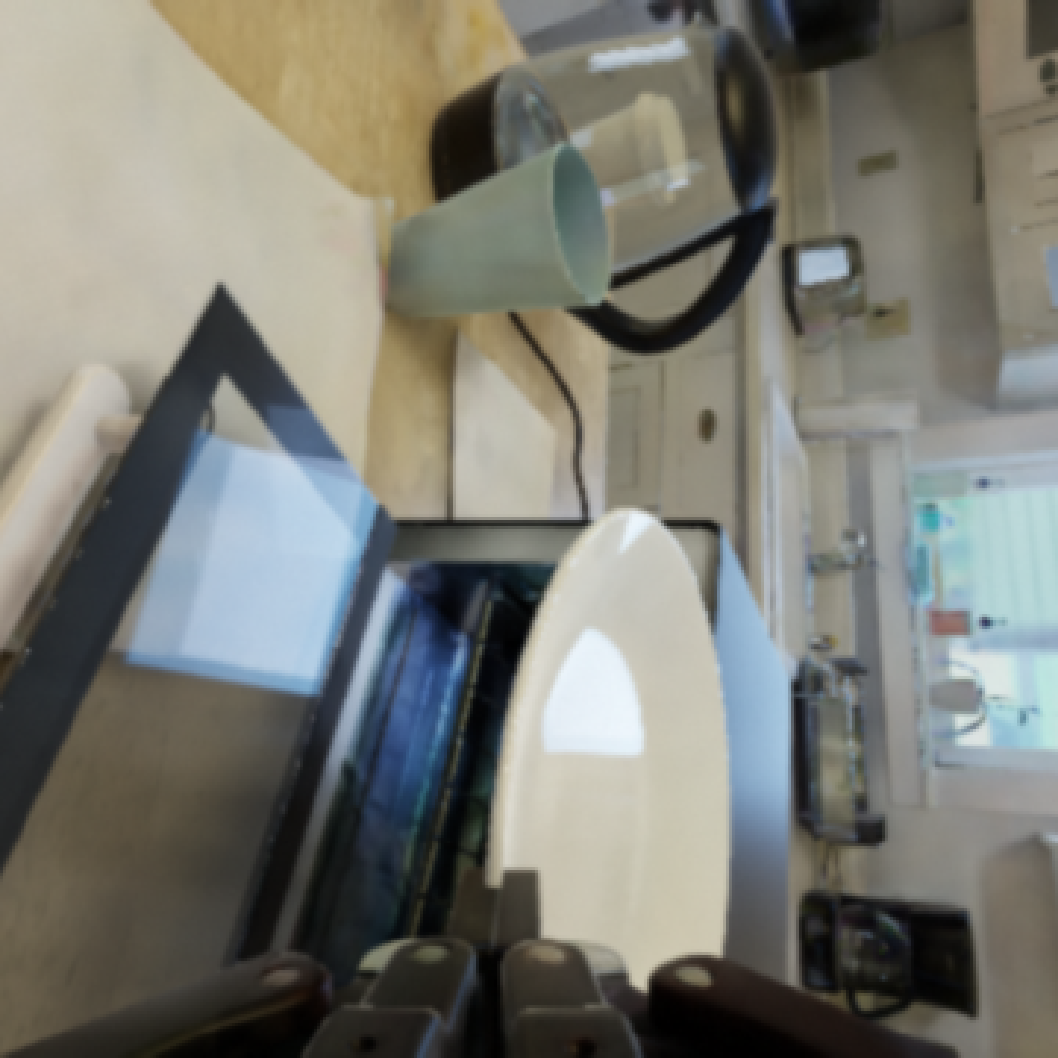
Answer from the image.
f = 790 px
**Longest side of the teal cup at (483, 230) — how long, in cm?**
approx. 13.2 centimetres

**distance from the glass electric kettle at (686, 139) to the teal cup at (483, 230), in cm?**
approx. 15.1 centimetres

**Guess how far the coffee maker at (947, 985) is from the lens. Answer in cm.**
approx. 153.0 centimetres

